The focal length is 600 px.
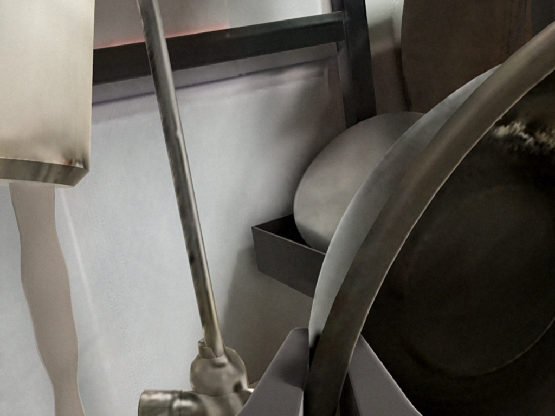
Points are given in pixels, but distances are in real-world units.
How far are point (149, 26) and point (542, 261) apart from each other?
0.18m

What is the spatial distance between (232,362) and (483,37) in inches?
10.04

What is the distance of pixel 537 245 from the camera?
15.9 cm

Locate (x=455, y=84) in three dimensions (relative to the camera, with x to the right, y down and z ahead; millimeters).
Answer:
(127, -88, 424)

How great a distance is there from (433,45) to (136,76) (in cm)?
21.1

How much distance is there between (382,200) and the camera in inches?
3.87

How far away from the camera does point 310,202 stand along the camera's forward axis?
1.328ft

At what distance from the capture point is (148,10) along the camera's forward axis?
250mm

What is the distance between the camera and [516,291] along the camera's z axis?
0.16m

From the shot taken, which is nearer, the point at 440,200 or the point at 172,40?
the point at 440,200

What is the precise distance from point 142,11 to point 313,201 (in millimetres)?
191

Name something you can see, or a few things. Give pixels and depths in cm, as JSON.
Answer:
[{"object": "black dish rack", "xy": [343, 30], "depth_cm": 42.6}]

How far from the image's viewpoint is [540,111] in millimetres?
146

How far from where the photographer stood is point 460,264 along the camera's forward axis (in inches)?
6.00

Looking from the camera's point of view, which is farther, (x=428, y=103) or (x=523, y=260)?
(x=428, y=103)

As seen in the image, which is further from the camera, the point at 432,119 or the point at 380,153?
the point at 380,153

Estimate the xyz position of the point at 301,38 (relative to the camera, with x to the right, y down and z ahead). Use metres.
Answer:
(0.016, -0.116, 0.406)

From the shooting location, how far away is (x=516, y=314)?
16.4cm
